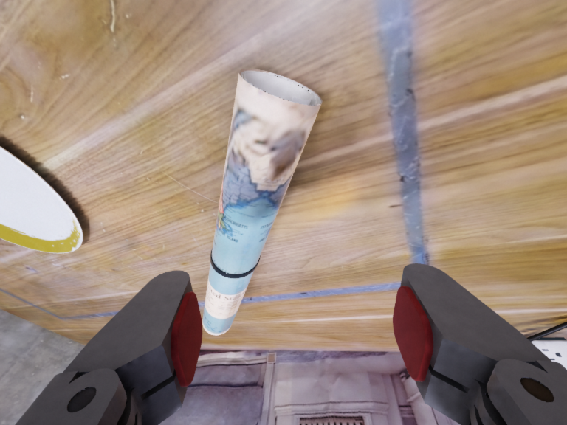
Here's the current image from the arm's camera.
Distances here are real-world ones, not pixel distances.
- distance from the point at (269, 129) to the point at (455, 284)?
- ~13.4 centimeters.
- Can you tell how far the point at (276, 241) is from the camera?
- ~31.7 centimeters.
- Camera-wise, the point at (71, 117) or the point at (269, 129), which is closer?
- The point at (269, 129).
- The point at (455, 284) — depth?
- ~9.7 centimeters.
- Depth check: is the point at (556, 240) in front of the point at (500, 360) from the camera's point of view? Yes or no?
- No.
- The point at (209, 205) is how far from the camera?
- ~28.9 centimeters.
- how far between the point at (276, 241) and the point at (500, 360)
- ~26.3 centimeters.
